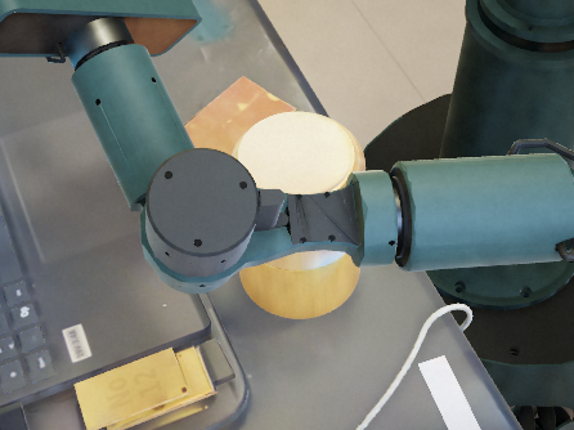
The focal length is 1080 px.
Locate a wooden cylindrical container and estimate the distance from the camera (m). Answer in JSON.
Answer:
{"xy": [326, 290], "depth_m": 0.724}

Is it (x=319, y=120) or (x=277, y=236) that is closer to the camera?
(x=277, y=236)

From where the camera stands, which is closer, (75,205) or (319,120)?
(319,120)

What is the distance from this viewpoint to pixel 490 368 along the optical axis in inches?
53.73

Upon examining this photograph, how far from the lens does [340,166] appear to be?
0.663 meters

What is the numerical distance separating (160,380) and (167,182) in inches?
8.58

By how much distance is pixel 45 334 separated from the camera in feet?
2.328

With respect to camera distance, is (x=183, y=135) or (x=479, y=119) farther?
(x=479, y=119)

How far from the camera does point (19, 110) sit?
0.829 meters

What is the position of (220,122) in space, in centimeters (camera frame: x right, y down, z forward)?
(-5.3, -7.3, 86.1)

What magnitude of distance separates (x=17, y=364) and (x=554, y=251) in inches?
13.72

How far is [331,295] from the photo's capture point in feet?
2.402

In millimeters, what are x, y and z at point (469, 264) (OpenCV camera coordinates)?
(96, 26, 568)

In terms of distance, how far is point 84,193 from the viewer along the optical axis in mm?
779

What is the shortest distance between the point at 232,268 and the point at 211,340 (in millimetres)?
177

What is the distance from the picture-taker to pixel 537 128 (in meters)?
1.183

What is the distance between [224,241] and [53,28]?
0.171m

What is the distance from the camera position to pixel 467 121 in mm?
1228
